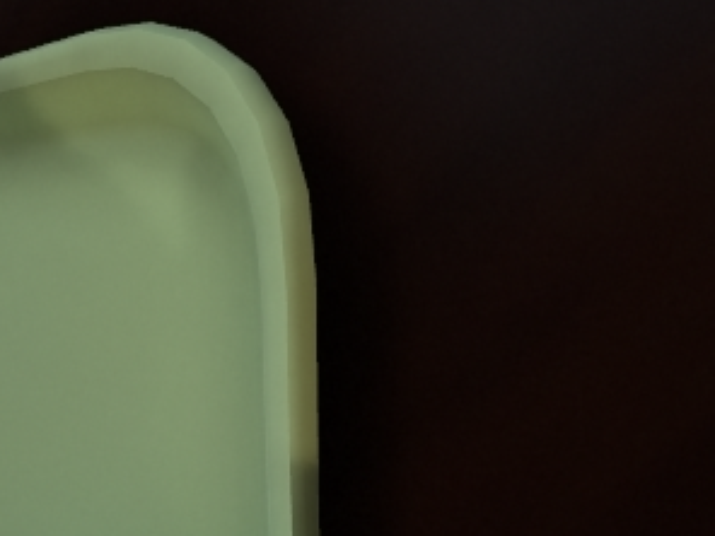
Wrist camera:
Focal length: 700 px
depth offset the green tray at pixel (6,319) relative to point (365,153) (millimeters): 32
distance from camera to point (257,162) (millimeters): 67
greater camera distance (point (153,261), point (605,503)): point (153,261)
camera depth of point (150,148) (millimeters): 90
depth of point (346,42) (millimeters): 79
